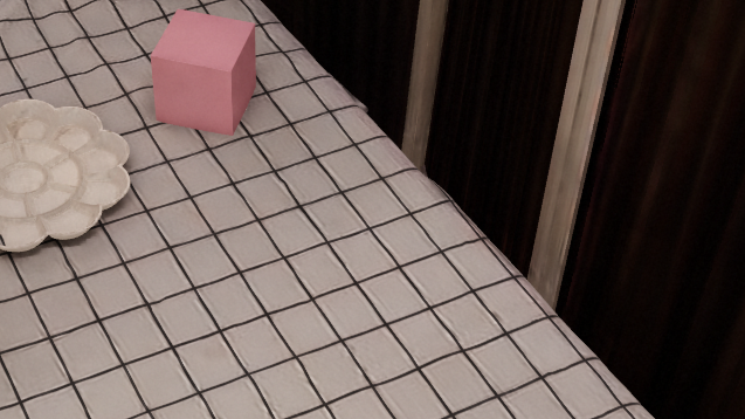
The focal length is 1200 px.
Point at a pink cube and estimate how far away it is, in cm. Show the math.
Location: (205, 68)
Opposite edges: (192, 128), (213, 15)
Apparent size = sqrt((213 - 192)**2 + (128 - 15)**2) = 115 px
True size ~ 9.7 cm
Distance = focal length * true size / apparent size = 1200 * 9.7 / 115 = 101.2 cm
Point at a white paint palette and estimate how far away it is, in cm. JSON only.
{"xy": [35, 164], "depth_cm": 99.8}
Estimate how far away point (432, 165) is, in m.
1.707
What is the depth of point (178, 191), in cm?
99.3
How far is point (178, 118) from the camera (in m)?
1.038
